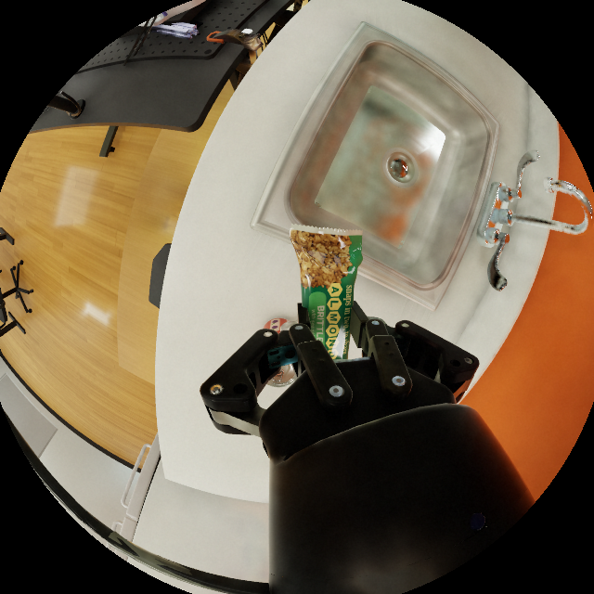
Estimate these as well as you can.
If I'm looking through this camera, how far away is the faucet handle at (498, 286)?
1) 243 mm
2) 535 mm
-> 1
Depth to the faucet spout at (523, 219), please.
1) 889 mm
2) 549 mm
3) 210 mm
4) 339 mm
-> 3
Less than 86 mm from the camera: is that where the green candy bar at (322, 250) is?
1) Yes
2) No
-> 2
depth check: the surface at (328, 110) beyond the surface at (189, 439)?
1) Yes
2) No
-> 2
